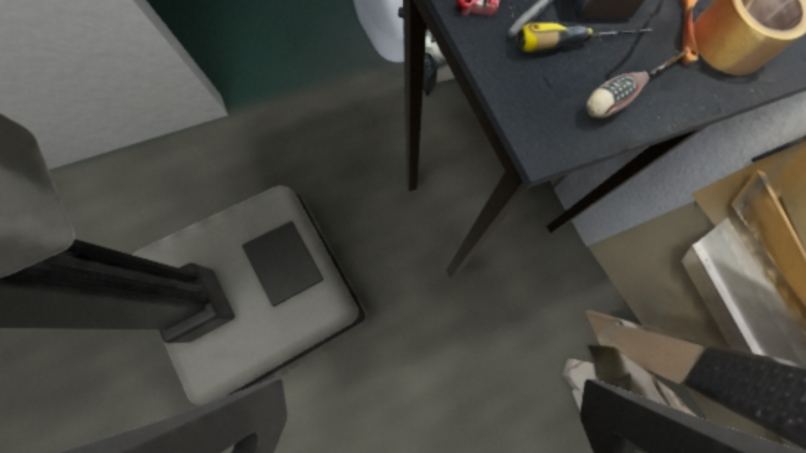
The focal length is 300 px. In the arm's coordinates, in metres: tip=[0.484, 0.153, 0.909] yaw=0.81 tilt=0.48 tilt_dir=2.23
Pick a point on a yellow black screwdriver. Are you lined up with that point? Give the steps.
Yellow black screwdriver: at (574, 36)
Going straight down, the gripper lands at: (411, 338)
Offset right in the picture ≈ 0.184 m
Offset up in the picture ≈ 0.367 m
Picture right, in the arm's axes = (cos(yaw), sin(yaw)) = (cos(0.81), sin(0.81)) = (0.689, 0.724)
Picture up, in the arm's axes = (-sin(yaw), cos(yaw)) = (-0.724, 0.689)
Move = offset right * picture right + offset up * picture up = 0.184 * (0.689, 0.724) + 0.367 * (-0.724, 0.689) = (-0.139, 0.386) m
Target = tip + move = (0.484, 0.153) + (-0.139, 0.386) = (0.345, 0.539) m
Length of the move = sqrt((-0.139)^2 + 0.386^2) = 0.410 m
Lined up (within 0.02 m)? 0.410 >= 0.02, so no
